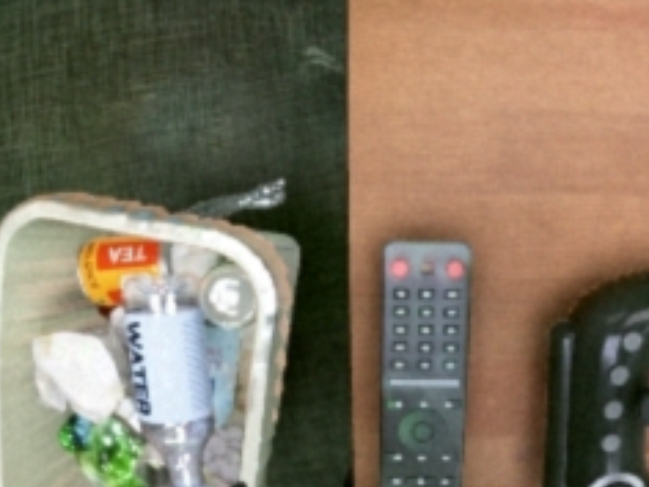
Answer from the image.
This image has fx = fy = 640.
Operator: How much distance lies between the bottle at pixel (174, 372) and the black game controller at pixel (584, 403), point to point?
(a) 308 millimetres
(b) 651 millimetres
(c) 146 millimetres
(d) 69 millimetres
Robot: (a)
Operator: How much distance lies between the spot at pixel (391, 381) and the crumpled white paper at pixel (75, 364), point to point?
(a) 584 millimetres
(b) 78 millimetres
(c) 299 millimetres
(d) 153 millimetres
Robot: (c)
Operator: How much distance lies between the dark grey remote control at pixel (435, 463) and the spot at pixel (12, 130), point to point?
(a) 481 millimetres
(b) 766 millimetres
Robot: (b)
